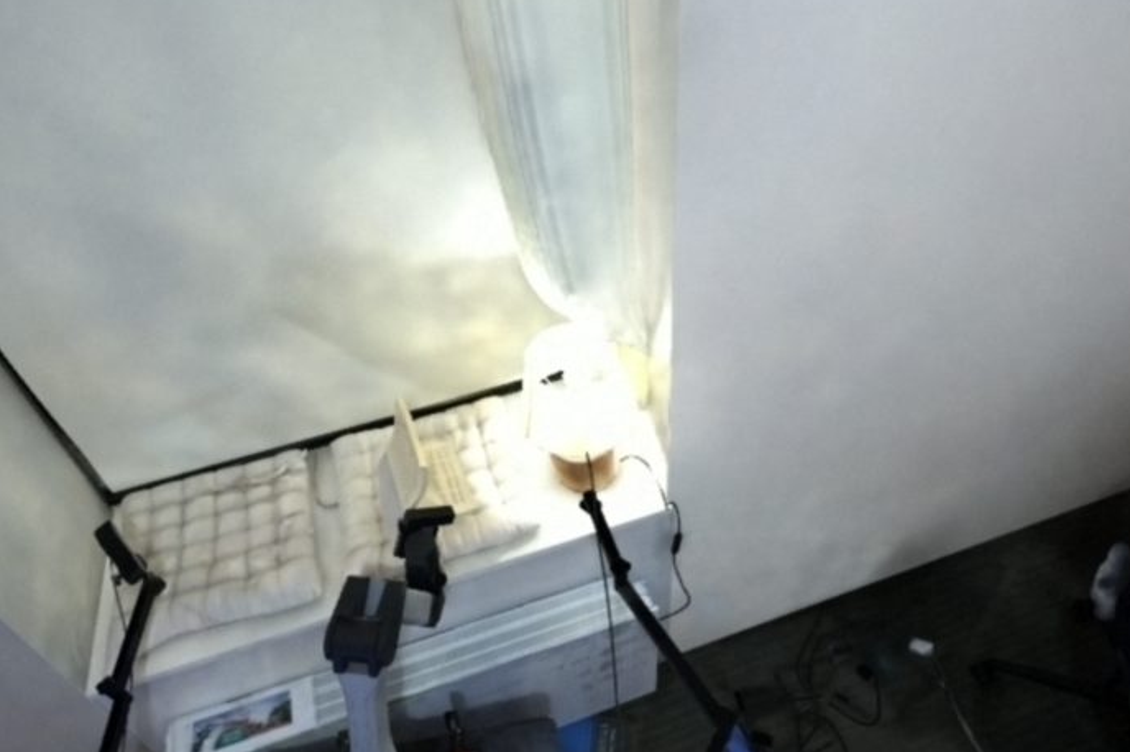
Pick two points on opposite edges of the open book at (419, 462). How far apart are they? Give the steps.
True span ≈ 17.7 cm
Opposite edges: (377, 479), (453, 449)
Apparent span = √((453 − 377)² + (479 − 449)²) = 82 px
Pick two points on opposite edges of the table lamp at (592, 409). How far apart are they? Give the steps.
True span ≈ 25.5 cm
Opposite edges: (520, 403), (638, 413)
Apparent span = √((638 − 520)² + (413 − 403)²) = 118 px
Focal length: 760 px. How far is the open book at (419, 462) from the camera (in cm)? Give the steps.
Depth = focal length × true span ÷ apparent span = 760 × 17.7 ÷ 82 = 164.0 cm
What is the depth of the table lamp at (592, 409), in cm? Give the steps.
Depth = focal length × true span ÷ apparent span = 760 × 25.5 ÷ 118 = 164.2 cm
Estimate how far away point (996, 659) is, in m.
2.018
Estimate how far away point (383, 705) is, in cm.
113.4
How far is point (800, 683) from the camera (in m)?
2.092
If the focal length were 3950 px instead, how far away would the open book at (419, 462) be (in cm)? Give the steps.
Depth = focal length × true span ÷ apparent span = 3950 × 17.7 ÷ 82 = 852.6 cm
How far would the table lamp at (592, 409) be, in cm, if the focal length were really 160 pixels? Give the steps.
Depth = focal length × true span ÷ apparent span = 160 × 25.5 ÷ 118 = 34.6 cm
